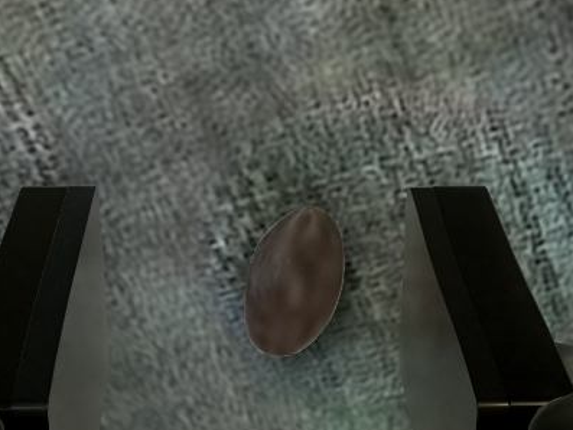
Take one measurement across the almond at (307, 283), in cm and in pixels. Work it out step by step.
Actual size ≈ 1.0 cm
Endpoints: (248, 269), (340, 292)
Apparent size = √((340 - 248)² + (292 - 269)²) = 95 px
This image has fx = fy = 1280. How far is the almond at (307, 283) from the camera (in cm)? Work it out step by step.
Distance = focal length × actual size / apparent size = 1280 × 1.0 / 95 = 13.5 cm
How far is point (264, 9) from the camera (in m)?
0.130
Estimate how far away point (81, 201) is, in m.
0.119
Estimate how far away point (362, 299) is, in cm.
14.7
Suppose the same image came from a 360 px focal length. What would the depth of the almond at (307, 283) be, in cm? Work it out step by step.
Distance = focal length × actual size / apparent size = 360 × 1.0 / 95 = 3.8 cm
